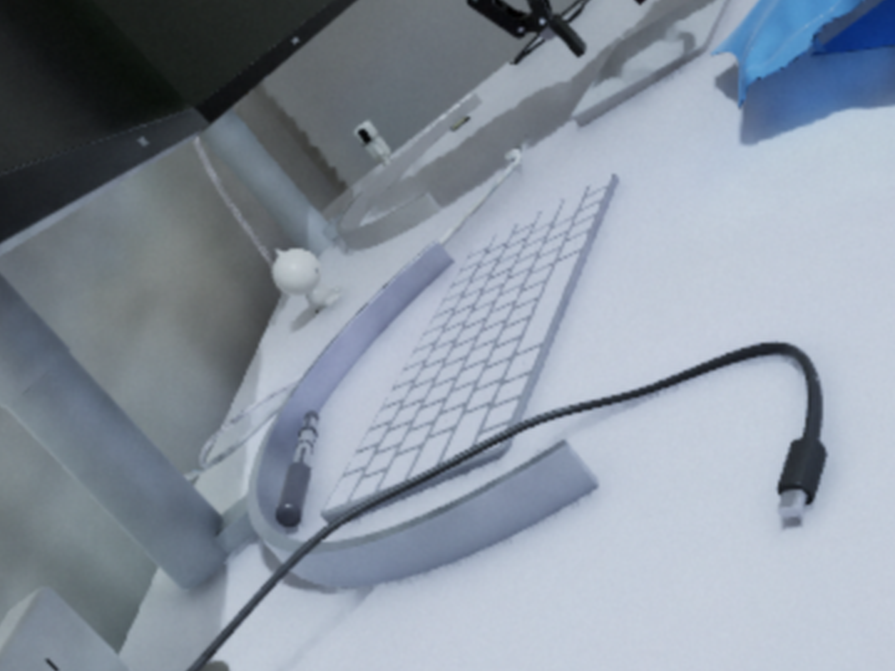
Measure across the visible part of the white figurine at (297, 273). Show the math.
Physical size ≈ 6.9 cm
Opposite edges: (275, 251), (330, 305)
Apparent size = √((330 - 275)² + (305 - 251)²) = 77 px
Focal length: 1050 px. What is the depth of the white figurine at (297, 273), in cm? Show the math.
Depth = focal length × physical size / apparent size = 1050 × 6.9 / 77 = 94.1 cm
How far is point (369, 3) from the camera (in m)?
1.734
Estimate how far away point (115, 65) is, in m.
0.654
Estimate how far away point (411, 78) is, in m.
1.771
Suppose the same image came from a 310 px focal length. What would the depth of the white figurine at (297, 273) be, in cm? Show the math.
Depth = focal length × physical size / apparent size = 310 × 6.9 / 77 = 27.8 cm
